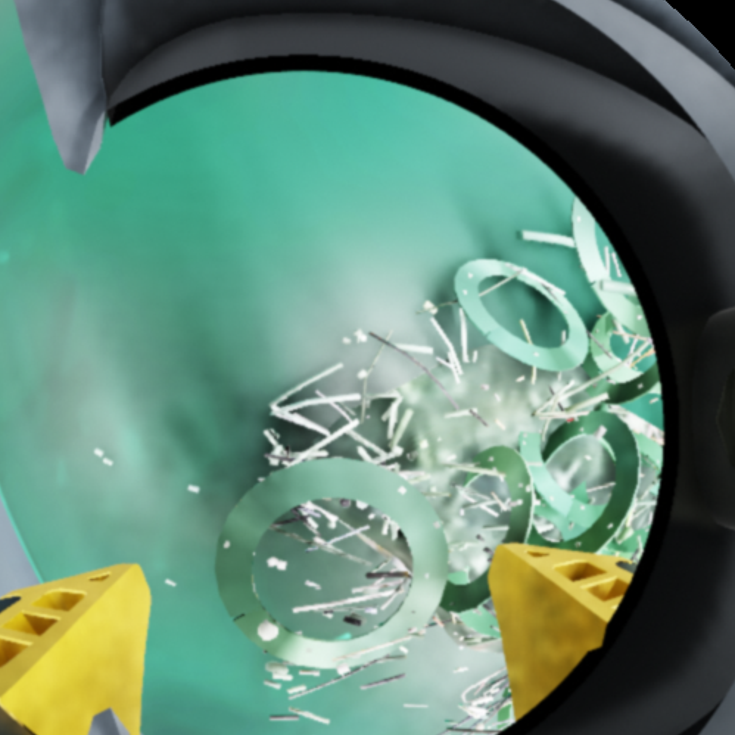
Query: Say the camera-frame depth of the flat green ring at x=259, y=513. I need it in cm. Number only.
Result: 9.6
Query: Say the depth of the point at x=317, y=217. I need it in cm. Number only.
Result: 18.0
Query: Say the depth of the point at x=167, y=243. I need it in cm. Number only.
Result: 17.0
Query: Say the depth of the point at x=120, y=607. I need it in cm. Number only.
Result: 6.4
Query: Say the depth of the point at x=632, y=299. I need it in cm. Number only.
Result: 17.2
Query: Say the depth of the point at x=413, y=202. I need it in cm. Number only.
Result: 18.6
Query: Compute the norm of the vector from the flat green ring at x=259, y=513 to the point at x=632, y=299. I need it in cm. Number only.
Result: 19.8
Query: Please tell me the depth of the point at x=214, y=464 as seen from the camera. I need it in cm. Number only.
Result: 16.4
